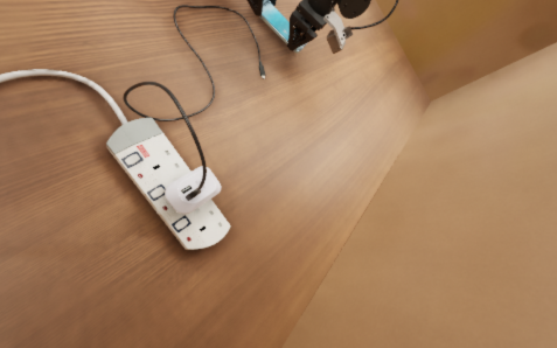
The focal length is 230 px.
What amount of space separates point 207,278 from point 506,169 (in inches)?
21.63

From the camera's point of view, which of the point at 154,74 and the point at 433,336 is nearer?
the point at 433,336

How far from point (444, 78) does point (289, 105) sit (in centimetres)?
92.1

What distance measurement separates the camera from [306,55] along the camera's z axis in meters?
0.61

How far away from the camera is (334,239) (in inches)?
19.75

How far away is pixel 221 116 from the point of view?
430mm

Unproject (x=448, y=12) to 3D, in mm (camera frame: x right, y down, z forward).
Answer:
(710, -666, 859)

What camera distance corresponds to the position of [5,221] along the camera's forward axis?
26.6cm

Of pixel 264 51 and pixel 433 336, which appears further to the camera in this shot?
pixel 264 51

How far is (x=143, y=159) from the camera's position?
0.32m

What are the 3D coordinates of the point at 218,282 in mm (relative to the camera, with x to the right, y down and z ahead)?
(-85, 163, 358)

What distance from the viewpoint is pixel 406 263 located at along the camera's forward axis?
358 millimetres

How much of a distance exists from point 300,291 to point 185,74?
0.45 m

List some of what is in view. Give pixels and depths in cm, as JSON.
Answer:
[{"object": "white power strip", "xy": [144, 165], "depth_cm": 32.2}, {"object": "phone", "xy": [277, 23], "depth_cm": 54.4}]

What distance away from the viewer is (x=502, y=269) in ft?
0.85

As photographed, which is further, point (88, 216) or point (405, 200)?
point (405, 200)

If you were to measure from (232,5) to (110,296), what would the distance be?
1.910ft

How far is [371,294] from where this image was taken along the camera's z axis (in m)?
0.35
